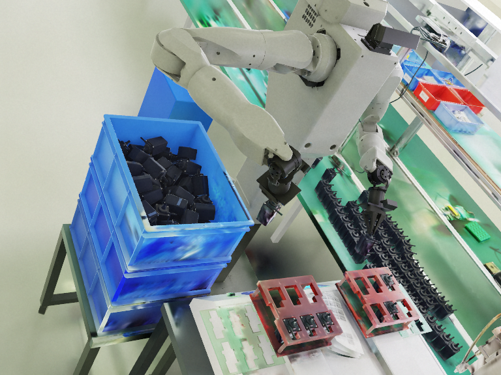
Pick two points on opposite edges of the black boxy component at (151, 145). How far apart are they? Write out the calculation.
Physical size: about 7.6 cm
Opposite edges: (144, 146), (166, 145)
Apparent size = sqrt((166 - 144)^2 + (146 - 145)^2) = 22 px
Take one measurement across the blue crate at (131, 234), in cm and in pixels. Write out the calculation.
Physical size: about 49.3 cm
Opposite edges: (149, 117), (196, 263)
Apparent size = sqrt((196 - 149)^2 + (263 - 117)^2) = 153 px
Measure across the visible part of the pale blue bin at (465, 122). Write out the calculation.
Physical size: about 21.6 cm
Opposite edges: (441, 100), (473, 133)
Apparent size = sqrt((473 - 441)^2 + (133 - 100)^2) = 46 px
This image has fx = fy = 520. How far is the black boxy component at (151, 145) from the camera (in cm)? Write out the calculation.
Depth = focal length * physical size / apparent size = 520 * 7.6 / 22 = 179.6 cm
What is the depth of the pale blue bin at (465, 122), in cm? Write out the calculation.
Depth = focal length * physical size / apparent size = 520 * 21.6 / 46 = 244.2 cm
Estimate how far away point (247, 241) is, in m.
2.291
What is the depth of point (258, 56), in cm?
152.1
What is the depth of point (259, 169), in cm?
199.9
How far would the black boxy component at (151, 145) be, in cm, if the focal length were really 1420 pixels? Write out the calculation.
Depth = focal length * physical size / apparent size = 1420 * 7.6 / 22 = 490.5 cm
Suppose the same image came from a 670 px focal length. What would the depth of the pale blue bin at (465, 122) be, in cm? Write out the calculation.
Depth = focal length * physical size / apparent size = 670 * 21.6 / 46 = 314.6 cm
